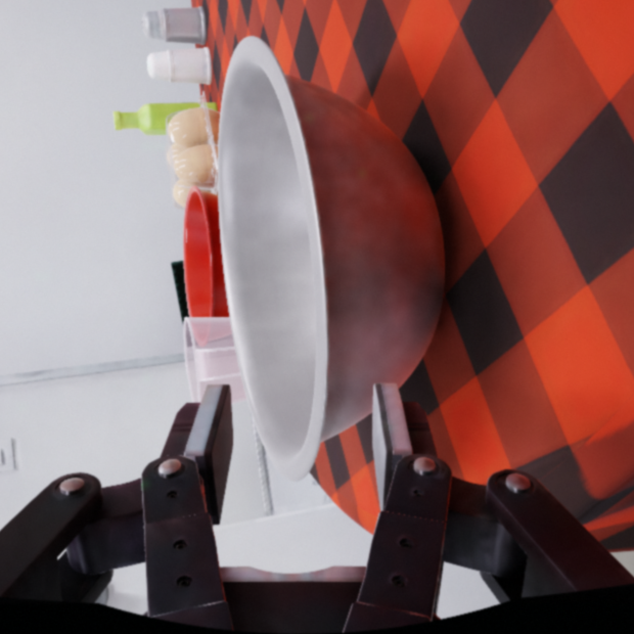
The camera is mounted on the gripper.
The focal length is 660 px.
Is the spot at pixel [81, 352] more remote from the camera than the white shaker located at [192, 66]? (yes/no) yes
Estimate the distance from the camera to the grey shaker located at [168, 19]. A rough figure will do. 77 centimetres
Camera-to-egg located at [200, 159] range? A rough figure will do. 67 centimetres
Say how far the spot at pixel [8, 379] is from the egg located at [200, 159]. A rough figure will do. 97 centimetres
